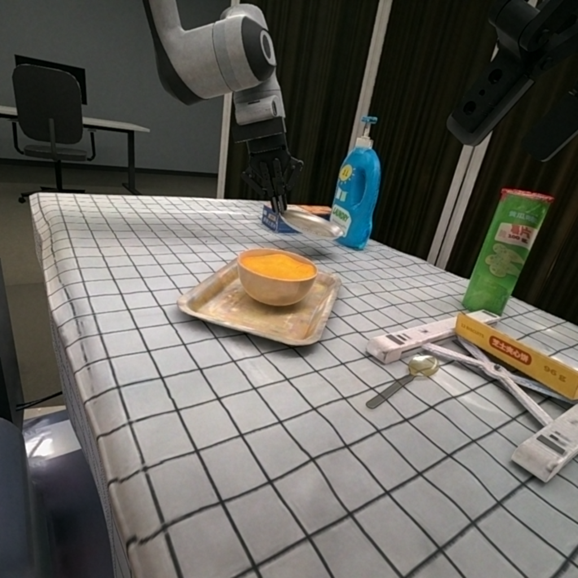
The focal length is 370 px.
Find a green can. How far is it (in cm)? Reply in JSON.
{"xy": [499, 284], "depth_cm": 58.9}
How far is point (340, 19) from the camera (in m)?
1.235
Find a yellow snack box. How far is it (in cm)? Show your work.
Location: (511, 349)
Endpoints: (512, 366), (524, 344)
Size in pixels = sqrt((524 - 512)**2 + (366 - 344)**2) = 25 px
True size ~ 3.0 cm
Depth = focal length * true size / size in pixels = 370 * 3.0 / 25 = 44.4 cm
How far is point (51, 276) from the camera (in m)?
0.527
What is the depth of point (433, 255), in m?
1.081
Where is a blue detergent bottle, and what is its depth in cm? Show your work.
Location: (357, 179)
Endpoints: (346, 247), (364, 148)
Size in pixels = sqrt((364 - 346)**2 + (247 - 148)**2) = 101 px
True size ~ 22.2 cm
Depth = focal length * true size / size in pixels = 370 * 22.2 / 101 = 81.3 cm
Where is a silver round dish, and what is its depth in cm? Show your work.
Location: (319, 224)
Endpoints: (279, 214), (342, 235)
Size in pixels = sqrt((342 - 279)**2 + (235 - 214)**2) = 66 px
True size ~ 13.7 cm
Depth = focal length * true size / size in pixels = 370 * 13.7 / 66 = 76.8 cm
